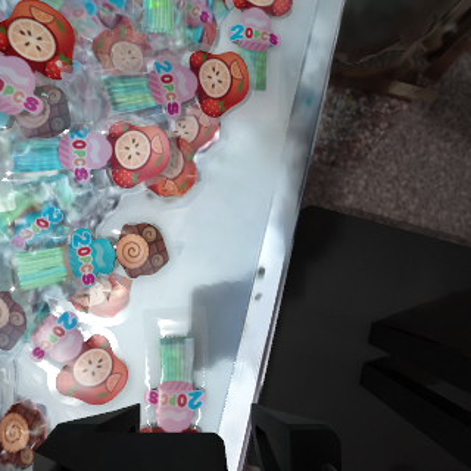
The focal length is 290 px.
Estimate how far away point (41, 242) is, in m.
0.248
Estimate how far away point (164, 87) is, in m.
0.256
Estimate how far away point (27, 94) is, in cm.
23.1
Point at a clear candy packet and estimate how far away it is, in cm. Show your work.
Pixel: (178, 402)
Edges: (146, 369), (207, 369)
Size in pixels = 207 - 146 = 61 px
Actual size ~ 5.6 cm
Depth = focal length * actual size / size in pixels = 290 * 5.6 / 61 = 26.6 cm
